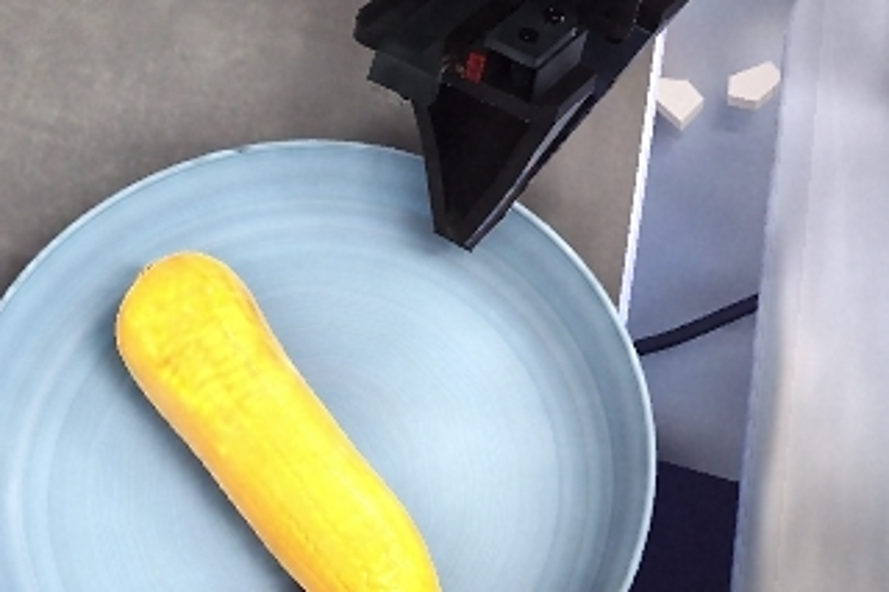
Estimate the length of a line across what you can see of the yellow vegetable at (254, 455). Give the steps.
Physical size ≈ 3.7 cm
Opposite edges: (217, 483), (324, 406)
Size in the image = √((324 - 217)² + (483 - 406)²) = 132 px
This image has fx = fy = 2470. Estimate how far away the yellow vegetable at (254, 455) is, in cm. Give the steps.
Distance = focal length × physical size / size in the image = 2470 × 3.7 / 132 = 69.2 cm
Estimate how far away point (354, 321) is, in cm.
71.8
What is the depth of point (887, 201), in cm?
71.5
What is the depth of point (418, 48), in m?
0.599
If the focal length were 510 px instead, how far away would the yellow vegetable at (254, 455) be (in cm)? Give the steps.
Distance = focal length × physical size / size in the image = 510 × 3.7 / 132 = 14.3 cm
